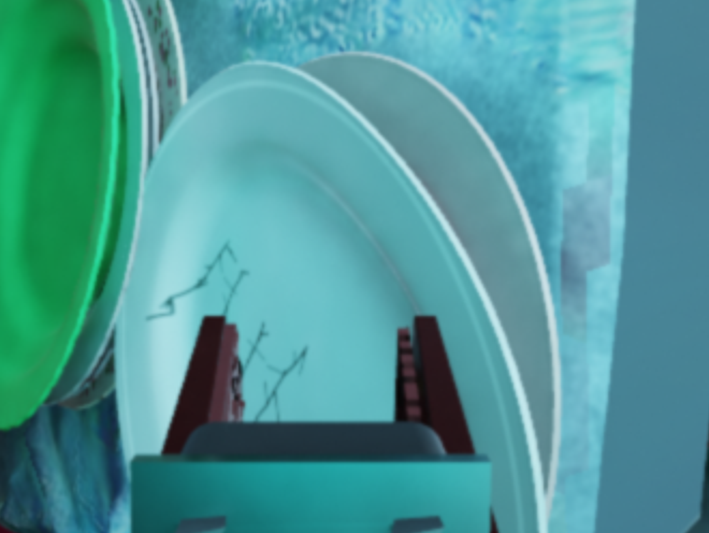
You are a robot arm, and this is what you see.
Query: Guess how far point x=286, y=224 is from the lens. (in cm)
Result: 33.8 centimeters
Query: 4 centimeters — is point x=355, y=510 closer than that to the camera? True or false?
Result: false
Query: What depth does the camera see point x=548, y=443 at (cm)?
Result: 24.1 centimeters
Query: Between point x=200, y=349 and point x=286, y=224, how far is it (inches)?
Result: 7.0 inches
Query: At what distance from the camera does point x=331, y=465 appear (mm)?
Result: 73 millimeters
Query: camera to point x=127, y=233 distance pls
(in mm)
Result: 407 millimeters
